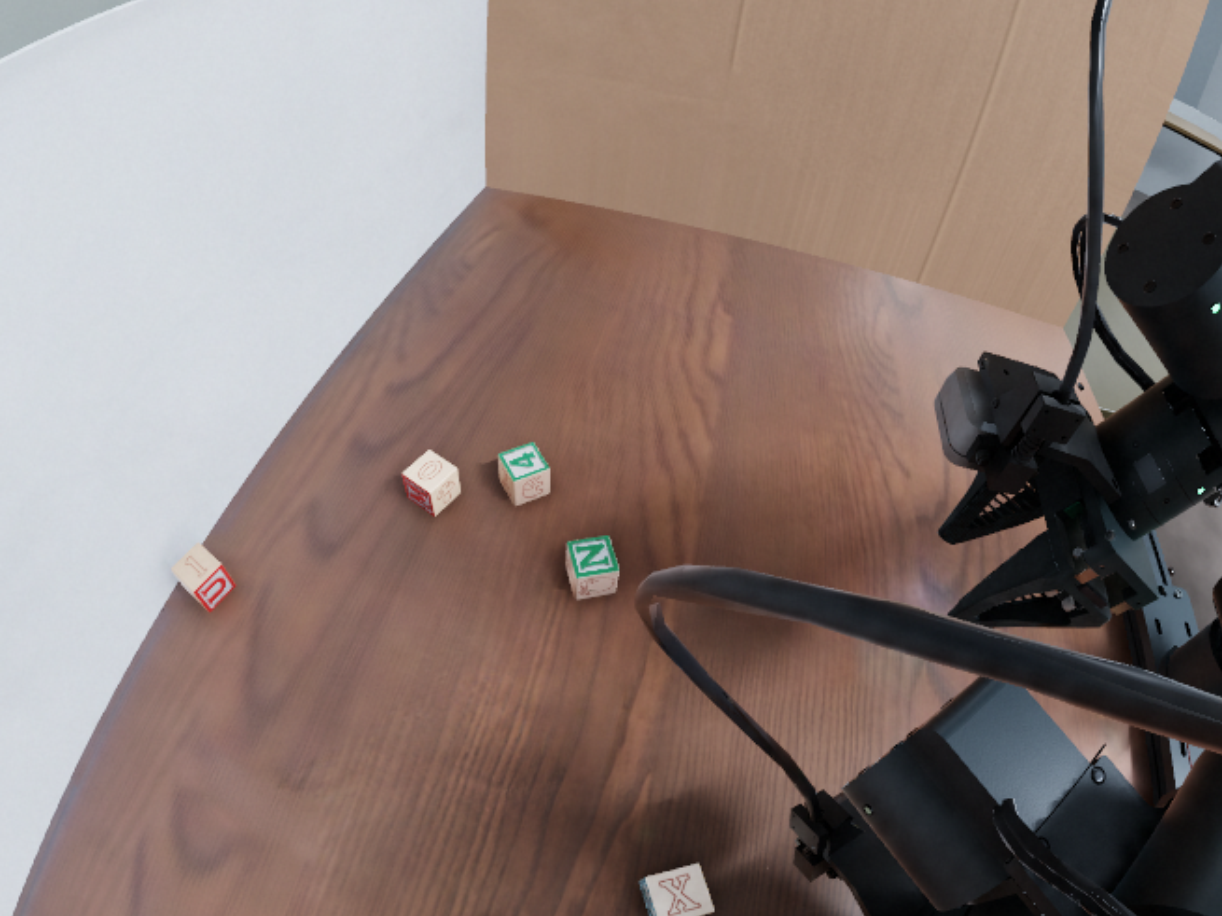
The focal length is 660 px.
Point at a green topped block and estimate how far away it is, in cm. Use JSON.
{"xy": [519, 480], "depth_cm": 45.9}
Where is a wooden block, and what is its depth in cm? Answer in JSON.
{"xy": [198, 575], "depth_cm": 35.8}
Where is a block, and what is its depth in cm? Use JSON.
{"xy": [588, 556], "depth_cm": 41.9}
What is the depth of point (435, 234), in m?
0.73
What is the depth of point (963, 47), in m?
0.59
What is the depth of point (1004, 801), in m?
0.13
